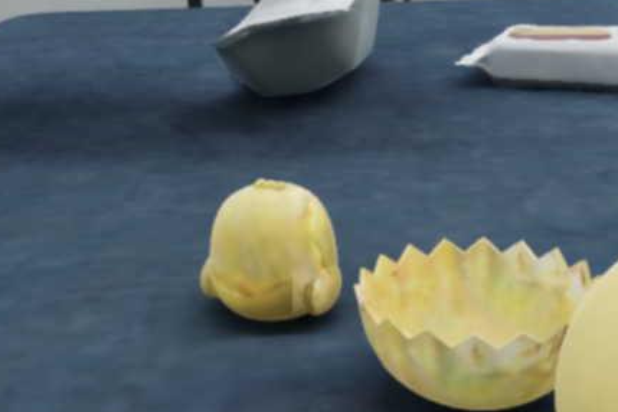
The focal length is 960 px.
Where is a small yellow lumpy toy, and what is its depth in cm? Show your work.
Location: (275, 258)
Endpoints: (260, 319), (295, 185)
Apparent size = √((295 − 260)² + (319 − 185)²) = 138 px
Physical size ≈ 3.2 cm
Depth = focal length × physical size / apparent size = 960 × 3.2 / 138 = 22.3 cm
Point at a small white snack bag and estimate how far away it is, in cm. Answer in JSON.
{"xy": [520, 51], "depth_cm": 47.3}
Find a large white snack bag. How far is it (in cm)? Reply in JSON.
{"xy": [316, 54], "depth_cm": 43.3}
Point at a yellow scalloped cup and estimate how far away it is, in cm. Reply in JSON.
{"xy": [512, 345], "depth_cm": 16.3}
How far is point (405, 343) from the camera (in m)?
0.169
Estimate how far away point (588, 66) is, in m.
0.464
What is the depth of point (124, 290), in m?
0.246
